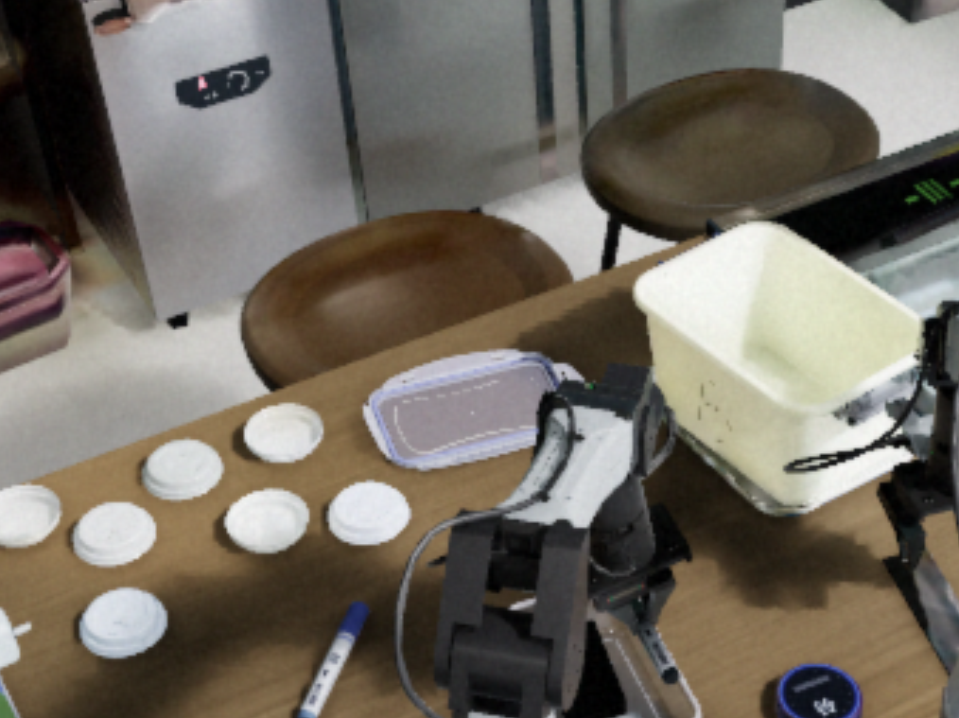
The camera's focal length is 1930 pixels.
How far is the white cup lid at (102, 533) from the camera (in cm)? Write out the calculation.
Actual span ≈ 8.0 cm
Edges: (73, 533), (156, 533)
Apparent span = 156 - 73 = 83 px
Depth = focal length × actual span / apparent span = 1930 × 8.0 / 83 = 186.0 cm
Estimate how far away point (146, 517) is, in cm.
194.4
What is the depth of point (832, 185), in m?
2.317
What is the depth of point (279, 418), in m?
2.053
